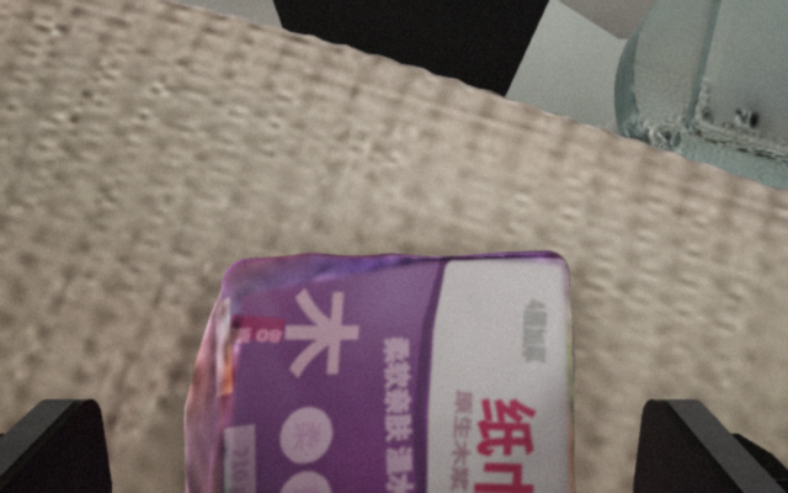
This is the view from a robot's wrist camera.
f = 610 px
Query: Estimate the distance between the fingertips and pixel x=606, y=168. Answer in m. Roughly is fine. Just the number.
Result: 0.10
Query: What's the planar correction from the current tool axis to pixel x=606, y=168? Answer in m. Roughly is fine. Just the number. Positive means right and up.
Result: (0.06, 0.03)
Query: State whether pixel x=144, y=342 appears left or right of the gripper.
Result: left
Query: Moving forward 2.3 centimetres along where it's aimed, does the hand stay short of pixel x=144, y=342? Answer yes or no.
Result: yes
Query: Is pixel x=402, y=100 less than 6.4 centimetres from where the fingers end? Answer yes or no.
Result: no
